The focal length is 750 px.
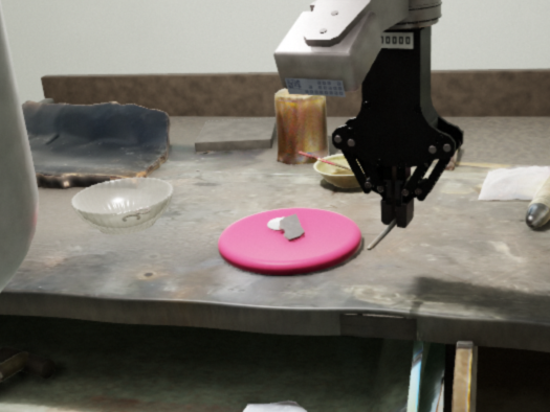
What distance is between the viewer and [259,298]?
0.565 meters

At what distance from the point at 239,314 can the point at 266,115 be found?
0.536m

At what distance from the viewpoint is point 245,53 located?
1425mm

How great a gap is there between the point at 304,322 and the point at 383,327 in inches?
2.28

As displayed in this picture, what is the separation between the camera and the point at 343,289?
569 mm

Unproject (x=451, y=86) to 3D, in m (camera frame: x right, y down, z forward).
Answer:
(0.229, -0.156, 0.975)

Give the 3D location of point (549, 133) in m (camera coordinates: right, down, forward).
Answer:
(0.328, -0.087, 0.892)

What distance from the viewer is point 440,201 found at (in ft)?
2.355

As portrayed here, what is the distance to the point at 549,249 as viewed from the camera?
1.983 feet

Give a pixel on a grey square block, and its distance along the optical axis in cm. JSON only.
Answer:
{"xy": [226, 135], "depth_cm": 93.6}

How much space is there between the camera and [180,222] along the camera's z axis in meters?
0.717

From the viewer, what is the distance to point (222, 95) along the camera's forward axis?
3.477 feet

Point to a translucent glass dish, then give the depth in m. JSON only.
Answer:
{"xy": [93, 204], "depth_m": 0.733}

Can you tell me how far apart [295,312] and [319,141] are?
0.337 meters

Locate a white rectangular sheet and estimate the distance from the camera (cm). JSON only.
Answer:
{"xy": [513, 180], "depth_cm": 73.6}

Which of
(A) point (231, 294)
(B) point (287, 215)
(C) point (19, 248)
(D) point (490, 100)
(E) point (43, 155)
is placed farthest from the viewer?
(D) point (490, 100)

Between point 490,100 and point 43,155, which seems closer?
point 43,155

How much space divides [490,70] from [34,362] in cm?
65.2

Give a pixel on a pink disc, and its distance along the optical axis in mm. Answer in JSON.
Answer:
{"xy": [309, 251], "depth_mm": 613}

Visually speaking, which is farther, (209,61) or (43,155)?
(209,61)

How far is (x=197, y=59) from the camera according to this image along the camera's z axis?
1453 millimetres
